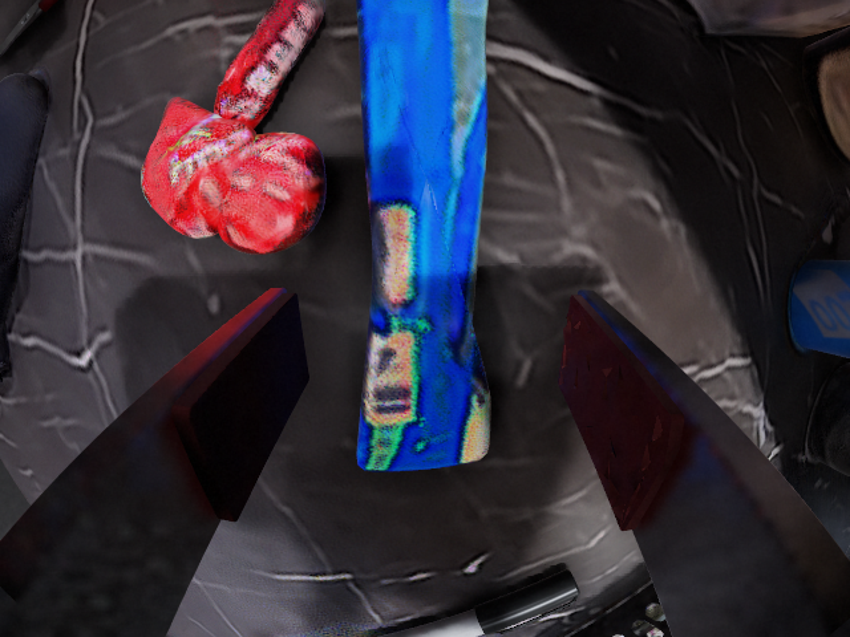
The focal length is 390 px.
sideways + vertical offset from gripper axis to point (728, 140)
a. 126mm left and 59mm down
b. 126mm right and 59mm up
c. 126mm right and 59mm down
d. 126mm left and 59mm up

b

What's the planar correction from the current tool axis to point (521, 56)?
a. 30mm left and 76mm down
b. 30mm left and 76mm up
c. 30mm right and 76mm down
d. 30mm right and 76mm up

d

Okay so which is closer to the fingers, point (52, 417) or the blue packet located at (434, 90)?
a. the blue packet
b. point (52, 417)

a

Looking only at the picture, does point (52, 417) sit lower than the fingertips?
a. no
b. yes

b

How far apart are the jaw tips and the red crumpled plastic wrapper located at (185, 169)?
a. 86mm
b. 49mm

a

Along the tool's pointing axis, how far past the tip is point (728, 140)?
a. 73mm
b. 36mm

a

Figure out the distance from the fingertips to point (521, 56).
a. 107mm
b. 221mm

a

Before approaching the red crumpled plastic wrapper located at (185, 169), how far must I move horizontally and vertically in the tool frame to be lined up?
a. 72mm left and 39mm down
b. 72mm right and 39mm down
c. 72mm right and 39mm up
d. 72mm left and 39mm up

d

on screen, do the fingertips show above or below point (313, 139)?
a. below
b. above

a

